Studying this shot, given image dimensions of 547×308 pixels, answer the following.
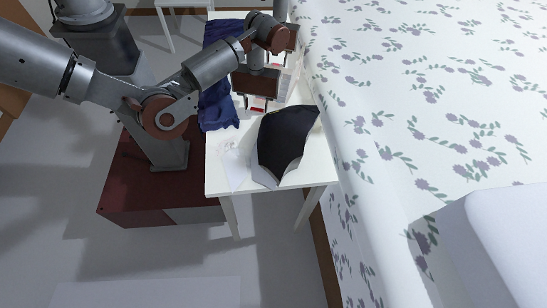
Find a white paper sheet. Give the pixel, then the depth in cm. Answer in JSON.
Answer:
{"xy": [232, 167], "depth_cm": 72.3}

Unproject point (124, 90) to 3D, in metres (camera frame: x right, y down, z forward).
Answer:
(-0.254, -0.108, 0.401)

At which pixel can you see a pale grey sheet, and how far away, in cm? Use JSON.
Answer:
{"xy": [256, 171], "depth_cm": 70.0}

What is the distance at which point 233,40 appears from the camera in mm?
526

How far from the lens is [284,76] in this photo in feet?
3.106

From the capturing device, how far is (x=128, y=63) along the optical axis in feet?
2.330

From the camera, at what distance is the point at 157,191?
1126mm

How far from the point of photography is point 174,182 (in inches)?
45.46

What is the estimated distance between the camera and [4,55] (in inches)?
11.41

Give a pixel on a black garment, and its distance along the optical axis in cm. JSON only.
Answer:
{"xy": [278, 128], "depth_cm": 70.3}

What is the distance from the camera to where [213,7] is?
226.6cm

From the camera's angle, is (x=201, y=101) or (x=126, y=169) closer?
(x=201, y=101)

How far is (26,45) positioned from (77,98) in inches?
3.12

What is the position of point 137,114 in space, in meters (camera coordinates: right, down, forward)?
(-0.230, -0.067, 0.396)

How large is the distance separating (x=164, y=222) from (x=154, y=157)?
36.6 cm

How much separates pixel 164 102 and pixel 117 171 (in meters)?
1.003

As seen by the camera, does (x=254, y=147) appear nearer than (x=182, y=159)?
Yes

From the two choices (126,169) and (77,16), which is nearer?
(77,16)

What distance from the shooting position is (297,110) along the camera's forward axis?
743mm

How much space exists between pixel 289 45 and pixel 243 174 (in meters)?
0.527

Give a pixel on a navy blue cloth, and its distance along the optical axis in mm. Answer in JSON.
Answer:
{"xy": [219, 107], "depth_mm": 850}
